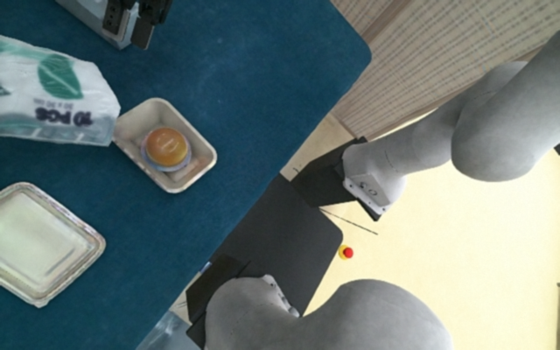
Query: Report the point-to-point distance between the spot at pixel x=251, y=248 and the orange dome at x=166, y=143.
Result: 71.3 cm
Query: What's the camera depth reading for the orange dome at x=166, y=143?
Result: 40.3 cm
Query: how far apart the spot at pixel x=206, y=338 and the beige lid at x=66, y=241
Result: 29.6 cm
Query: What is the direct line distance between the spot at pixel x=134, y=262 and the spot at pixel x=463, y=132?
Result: 60.2 cm
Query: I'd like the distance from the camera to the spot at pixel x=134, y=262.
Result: 41.3 cm
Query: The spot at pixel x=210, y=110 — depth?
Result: 53.6 cm
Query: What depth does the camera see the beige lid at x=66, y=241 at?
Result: 37.7 cm
